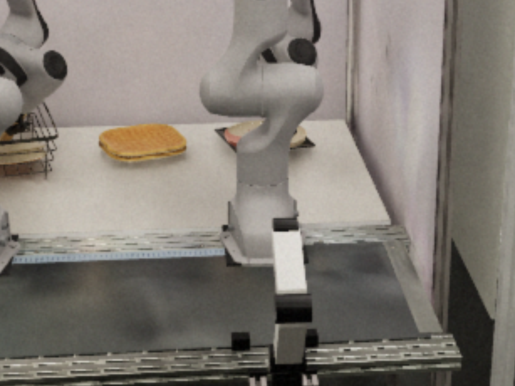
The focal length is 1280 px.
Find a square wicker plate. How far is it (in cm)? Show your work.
Location: (171, 140)
Edges: (104, 145), (182, 134)
Apparent size = √((182 - 104)² + (145 - 134)²) = 79 px
Physical size ≈ 20.5 cm
Depth = focal length × physical size / apparent size = 1280 × 20.5 / 79 = 332.2 cm
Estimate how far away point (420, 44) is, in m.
2.60
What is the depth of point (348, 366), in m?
2.27
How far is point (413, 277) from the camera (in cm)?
259.1
